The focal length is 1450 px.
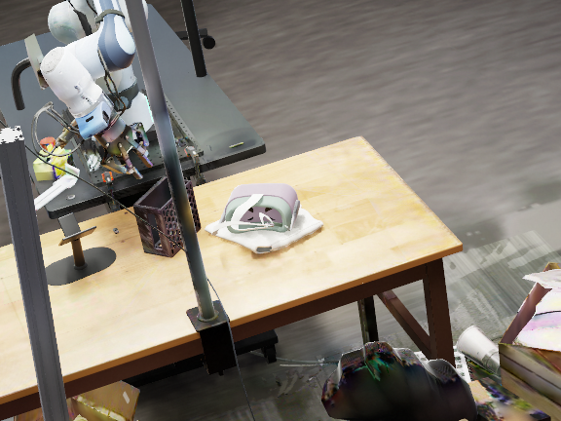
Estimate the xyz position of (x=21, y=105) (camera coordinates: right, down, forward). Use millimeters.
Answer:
(-702, -284, 3940)

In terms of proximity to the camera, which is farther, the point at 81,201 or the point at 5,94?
the point at 5,94

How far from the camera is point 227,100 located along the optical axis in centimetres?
407.5

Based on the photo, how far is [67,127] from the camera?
3.270 meters

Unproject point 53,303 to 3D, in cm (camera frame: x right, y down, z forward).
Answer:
(-51.5, 21.1, 328.8)

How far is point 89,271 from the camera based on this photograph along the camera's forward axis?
11.073 ft

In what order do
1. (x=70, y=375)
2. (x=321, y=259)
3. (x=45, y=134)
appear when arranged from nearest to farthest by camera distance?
(x=70, y=375), (x=321, y=259), (x=45, y=134)

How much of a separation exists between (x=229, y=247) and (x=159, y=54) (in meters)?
1.208

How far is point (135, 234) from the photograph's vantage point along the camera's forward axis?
3.491 metres

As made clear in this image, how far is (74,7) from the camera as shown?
11.867 ft

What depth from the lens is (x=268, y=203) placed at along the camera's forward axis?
3.339 m

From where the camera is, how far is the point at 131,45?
3.235 m

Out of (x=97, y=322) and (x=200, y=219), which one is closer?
(x=97, y=322)

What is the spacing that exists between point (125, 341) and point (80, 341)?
0.103 meters

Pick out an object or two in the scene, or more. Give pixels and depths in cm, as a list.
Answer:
- white bracket (67,181): 380.4 cm
- headset (264,198): 335.5 cm
- black stand (73,268): 339.5 cm

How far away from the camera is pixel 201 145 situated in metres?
3.872

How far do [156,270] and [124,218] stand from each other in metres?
0.270

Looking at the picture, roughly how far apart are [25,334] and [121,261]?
0.314 m
